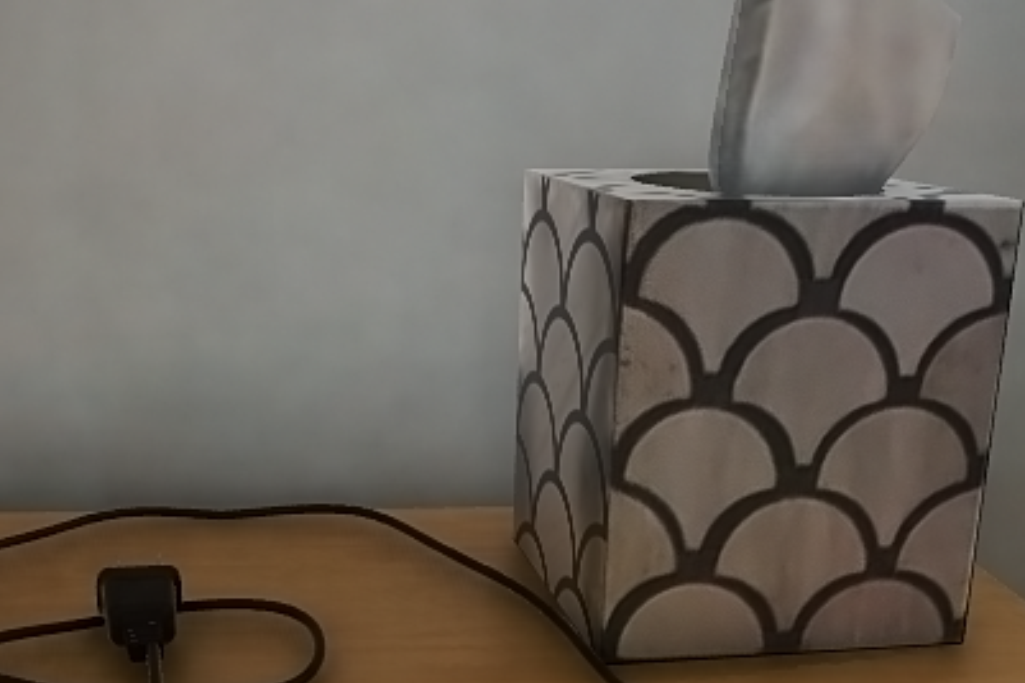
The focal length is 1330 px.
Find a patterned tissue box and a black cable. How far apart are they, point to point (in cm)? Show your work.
Patterned tissue box: at (704, 336), depth ≈ 35.6 cm
Black cable: at (144, 628), depth ≈ 36.8 cm
Difference across the image ≈ 17.1 cm
Depth difference = 36.8 - 35.6 = 1.2 cm
Straight-line distance = √(difference across the image² + depth difference²) = √(17.1² + 1.2²) = 17.1 cm
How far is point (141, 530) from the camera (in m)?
0.484
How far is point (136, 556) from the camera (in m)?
0.458
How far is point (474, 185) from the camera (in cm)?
52.3
